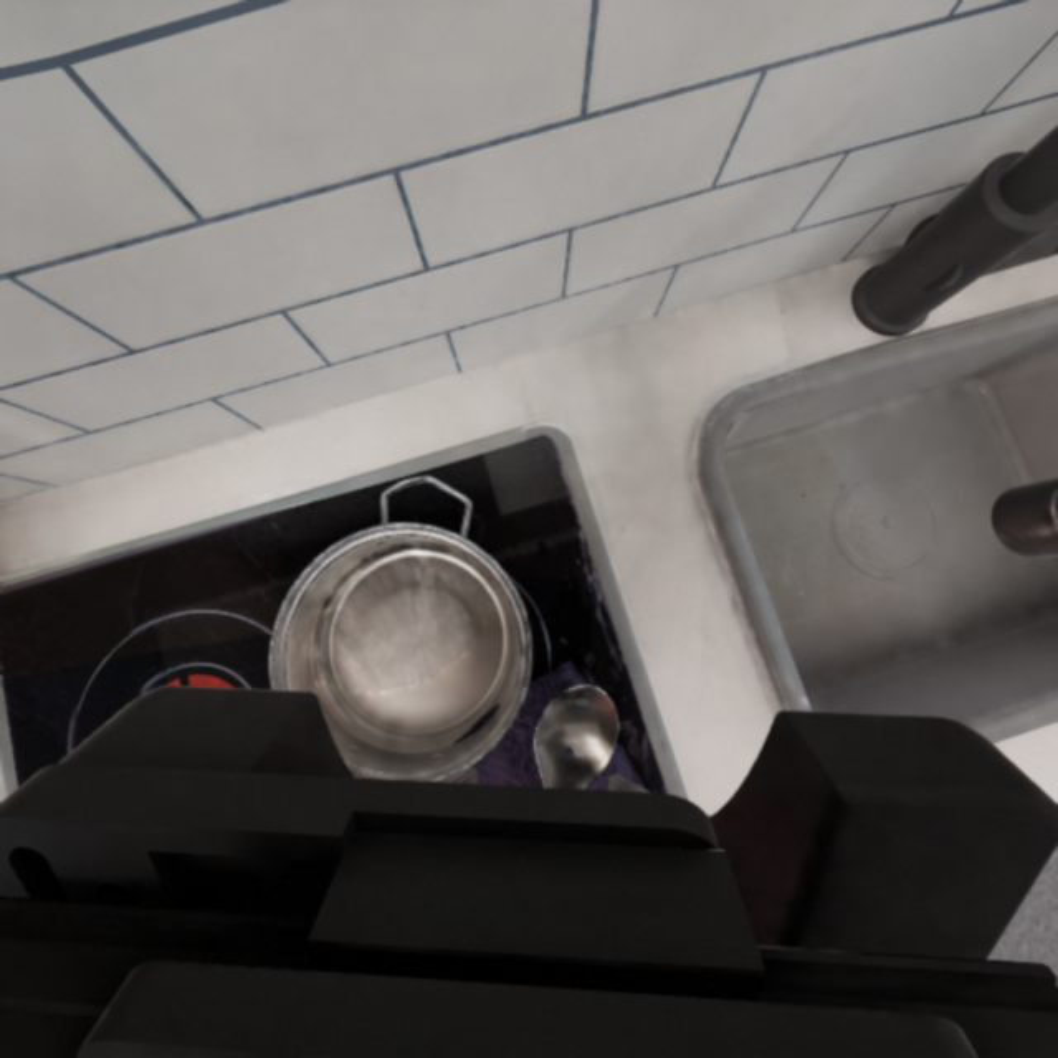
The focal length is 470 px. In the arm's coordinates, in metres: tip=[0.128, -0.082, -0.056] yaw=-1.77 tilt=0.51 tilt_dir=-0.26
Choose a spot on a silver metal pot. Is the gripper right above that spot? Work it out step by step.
Silver metal pot: at (372, 609)
Spot straight below the gripper: (540, 740)
Offset right in the picture ≈ -0.075 m
Offset up in the picture ≈ 0.049 m
Picture right, in the arm's axes = (cos(yaw), sin(yaw)) = (cos(-1.77), sin(-1.77)) = (-0.198, -0.980)
Picture up, in the arm's axes = (-sin(yaw), cos(yaw)) = (0.980, -0.198)
Move = offset right * picture right + offset up * picture up = -0.075 * (-0.198, -0.980) + 0.049 * (0.980, -0.198) = (0.063, 0.064) m
Target = tip + move = (0.128, -0.082) + (0.063, 0.064) = (0.191, -0.018) m
Length of the move = sqrt(0.063^2 + 0.064^2) = 0.090 m
Lined up (within 0.02 m)? 0.090 >= 0.02, so no
